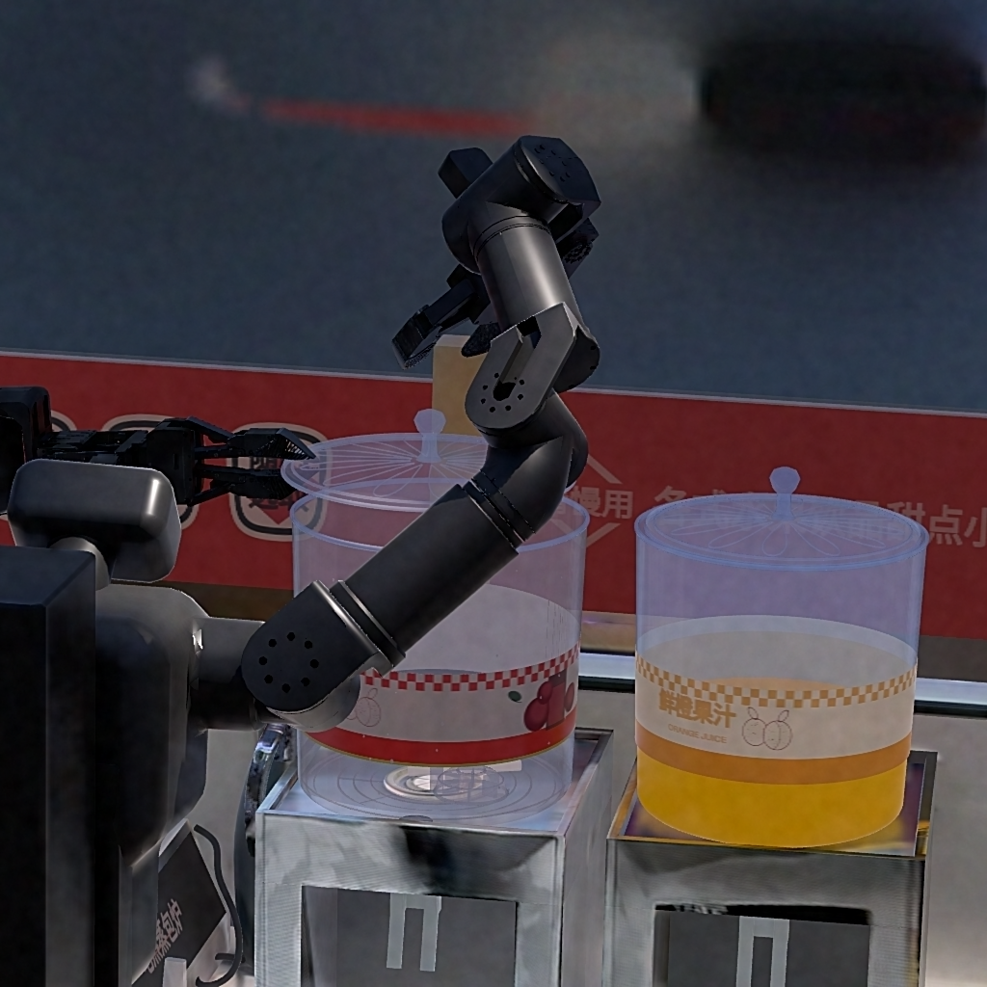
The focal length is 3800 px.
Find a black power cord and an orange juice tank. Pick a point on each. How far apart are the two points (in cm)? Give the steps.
Black power cord: pixel (205, 834), depth: about 425.0 cm
Orange juice tank: pixel (789, 724), depth: about 371.6 cm
Gap across the image: about 63.2 cm
Depth gap = 425.0 - 371.6 = 53.4 cm
Total distance = sqrt(gap across the image^2 + depth gap^2) = sqrt(63.2^2 + 53.4^2) = 82.7 cm
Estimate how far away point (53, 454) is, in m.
3.853
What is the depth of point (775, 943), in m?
3.778
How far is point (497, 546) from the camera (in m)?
3.382
